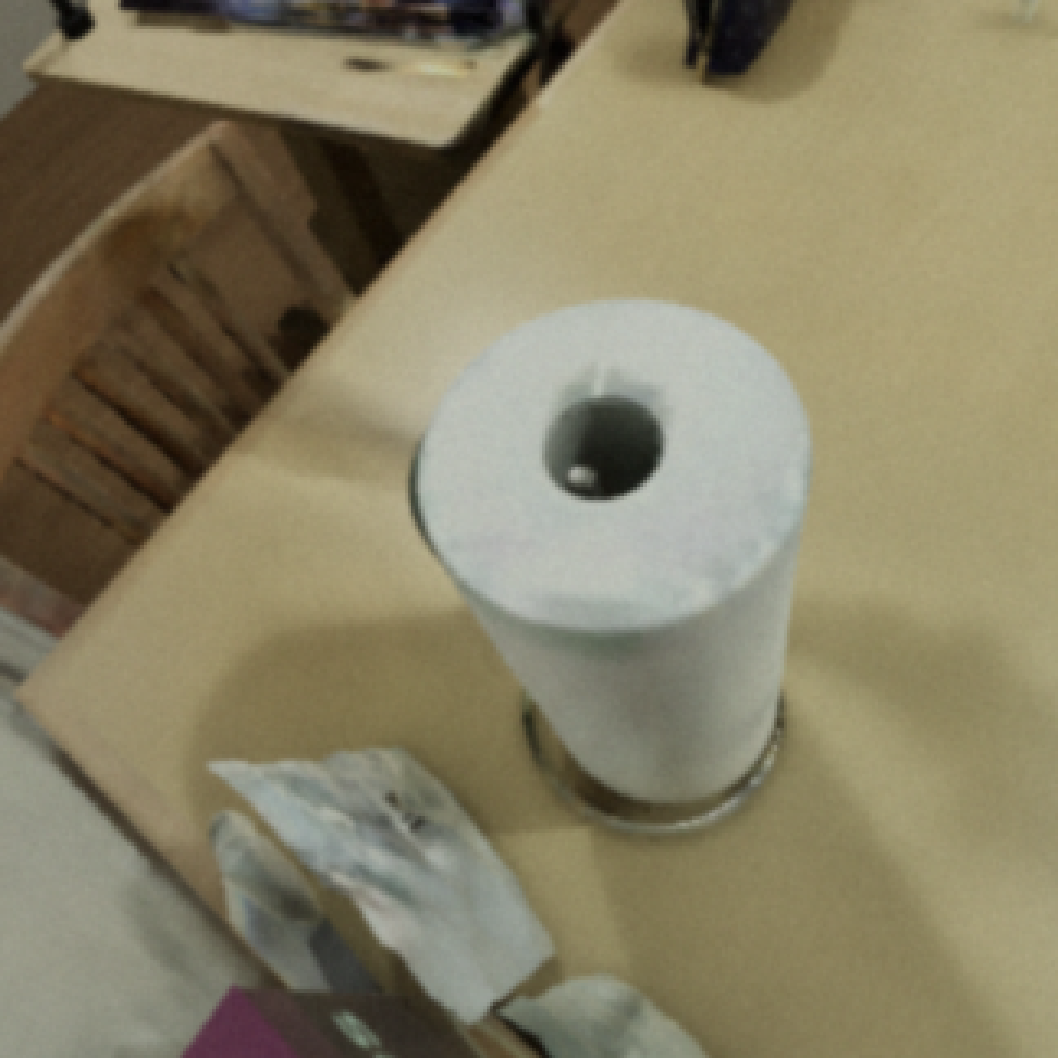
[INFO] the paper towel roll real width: 12.8cm
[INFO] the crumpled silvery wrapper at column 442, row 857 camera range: 45.1cm
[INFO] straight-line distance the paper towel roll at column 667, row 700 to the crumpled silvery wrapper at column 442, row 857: 18.5cm
